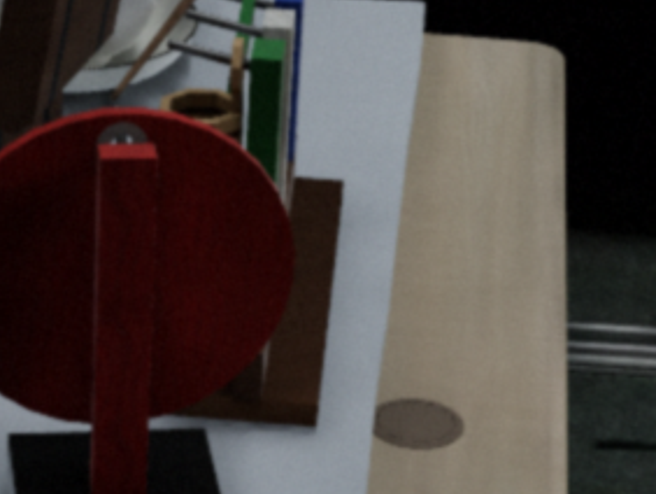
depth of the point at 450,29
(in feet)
10.2 ft
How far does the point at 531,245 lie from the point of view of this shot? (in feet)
5.8 ft
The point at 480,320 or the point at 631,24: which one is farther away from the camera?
The point at 631,24
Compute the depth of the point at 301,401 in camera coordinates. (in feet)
5.0 ft
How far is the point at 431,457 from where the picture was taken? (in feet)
5.1 ft
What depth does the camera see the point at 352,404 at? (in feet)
5.1 ft
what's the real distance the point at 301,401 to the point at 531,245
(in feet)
1.0 ft
